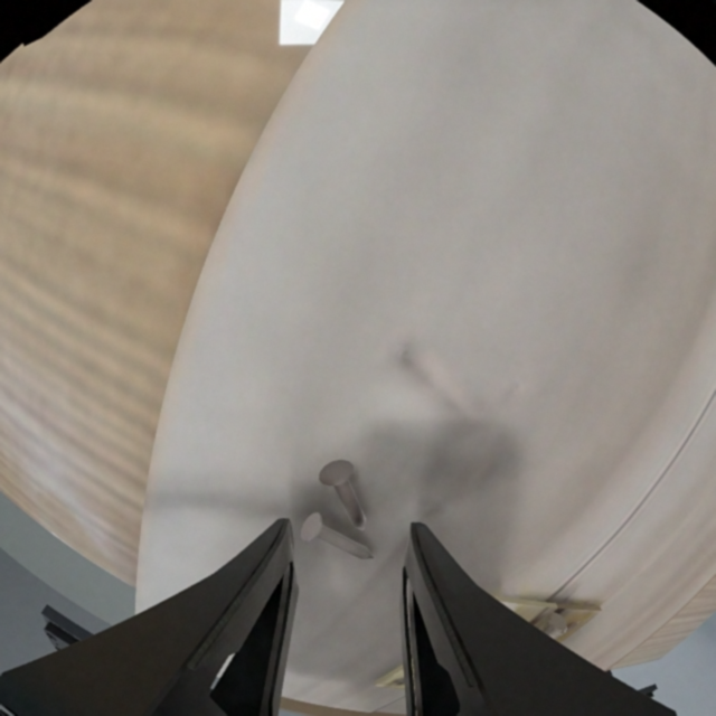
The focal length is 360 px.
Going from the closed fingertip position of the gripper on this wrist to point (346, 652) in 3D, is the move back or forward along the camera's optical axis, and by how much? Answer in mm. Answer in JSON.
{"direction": "forward", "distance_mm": 39}

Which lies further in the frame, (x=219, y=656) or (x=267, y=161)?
(x=267, y=161)

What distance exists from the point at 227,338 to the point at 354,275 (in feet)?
0.11

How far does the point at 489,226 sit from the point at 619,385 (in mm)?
60

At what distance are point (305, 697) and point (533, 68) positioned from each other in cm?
31.0

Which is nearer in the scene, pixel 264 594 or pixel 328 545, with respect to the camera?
pixel 264 594

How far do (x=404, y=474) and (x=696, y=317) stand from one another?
0.10 m

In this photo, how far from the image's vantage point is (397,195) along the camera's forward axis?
73mm

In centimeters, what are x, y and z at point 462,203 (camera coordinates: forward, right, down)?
(7.3, 2.3, -3.4)

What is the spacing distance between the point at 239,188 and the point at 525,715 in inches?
4.07

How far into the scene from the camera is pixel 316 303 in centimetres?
8.1

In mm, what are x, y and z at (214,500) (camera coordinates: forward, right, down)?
(100, -45, 44)

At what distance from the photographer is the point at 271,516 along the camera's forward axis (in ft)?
0.33

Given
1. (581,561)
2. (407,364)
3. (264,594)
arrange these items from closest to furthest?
(264,594), (407,364), (581,561)

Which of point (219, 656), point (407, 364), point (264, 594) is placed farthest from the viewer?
point (407, 364)

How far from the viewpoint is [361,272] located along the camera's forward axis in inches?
3.09

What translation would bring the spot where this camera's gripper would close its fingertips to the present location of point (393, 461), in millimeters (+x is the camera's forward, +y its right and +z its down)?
(3, 12, -23)

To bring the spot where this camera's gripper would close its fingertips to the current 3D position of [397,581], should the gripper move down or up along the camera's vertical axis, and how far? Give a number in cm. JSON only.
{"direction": "down", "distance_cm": 2.8}

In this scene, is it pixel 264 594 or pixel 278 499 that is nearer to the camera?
pixel 264 594

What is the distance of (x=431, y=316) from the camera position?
0.08m

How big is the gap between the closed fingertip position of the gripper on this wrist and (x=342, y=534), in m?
0.01

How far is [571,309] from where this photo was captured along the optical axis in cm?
7.9

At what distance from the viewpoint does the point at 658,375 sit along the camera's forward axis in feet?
0.28

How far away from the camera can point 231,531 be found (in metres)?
0.10

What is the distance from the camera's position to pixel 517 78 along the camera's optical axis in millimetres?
62

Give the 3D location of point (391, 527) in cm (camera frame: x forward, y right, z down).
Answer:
(10.1, 1.0, 5.1)

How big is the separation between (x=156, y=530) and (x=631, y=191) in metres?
0.18
